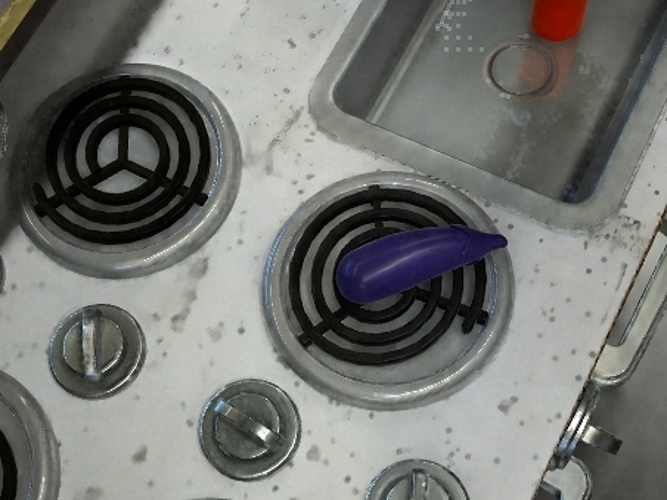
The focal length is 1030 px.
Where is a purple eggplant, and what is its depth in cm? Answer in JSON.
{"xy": [402, 252], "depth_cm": 51.1}
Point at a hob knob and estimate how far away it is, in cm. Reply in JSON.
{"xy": [95, 360], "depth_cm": 53.8}
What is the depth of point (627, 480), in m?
1.054
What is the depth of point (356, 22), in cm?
61.5
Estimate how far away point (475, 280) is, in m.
0.533
